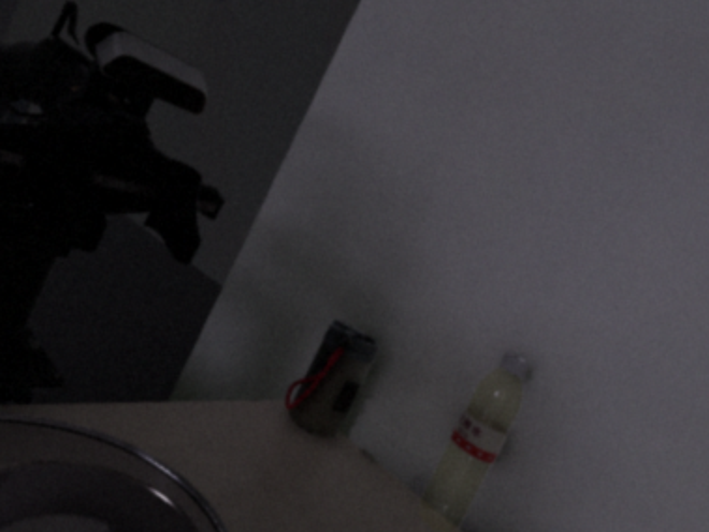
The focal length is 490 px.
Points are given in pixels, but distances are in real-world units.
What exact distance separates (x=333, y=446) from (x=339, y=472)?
6.4cm

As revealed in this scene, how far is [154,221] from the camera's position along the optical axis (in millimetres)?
361

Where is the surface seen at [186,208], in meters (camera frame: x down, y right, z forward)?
(-0.039, -0.114, 0.334)

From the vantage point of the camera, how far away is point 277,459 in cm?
55.7

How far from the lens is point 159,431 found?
19.82 inches

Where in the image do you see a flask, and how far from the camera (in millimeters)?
(335, 399), 659 millimeters

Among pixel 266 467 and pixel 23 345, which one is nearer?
pixel 23 345

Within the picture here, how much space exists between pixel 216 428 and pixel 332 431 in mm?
173

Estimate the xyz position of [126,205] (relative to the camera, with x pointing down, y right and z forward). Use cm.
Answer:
(-4.5, -16.9, 36.6)

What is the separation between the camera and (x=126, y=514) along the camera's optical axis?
0.979ft

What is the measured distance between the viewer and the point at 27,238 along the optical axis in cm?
40.9

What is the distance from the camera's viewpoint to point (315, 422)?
25.95 inches

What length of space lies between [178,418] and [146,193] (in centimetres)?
29.1

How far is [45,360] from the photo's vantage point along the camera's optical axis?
0.47 m

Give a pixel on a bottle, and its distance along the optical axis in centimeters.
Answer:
(485, 428), 55.4 centimeters

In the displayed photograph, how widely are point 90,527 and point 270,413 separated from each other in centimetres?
37.8

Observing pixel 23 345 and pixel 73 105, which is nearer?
pixel 73 105

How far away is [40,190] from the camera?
0.31 m

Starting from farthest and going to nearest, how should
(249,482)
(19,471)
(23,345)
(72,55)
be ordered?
(249,482)
(23,345)
(72,55)
(19,471)
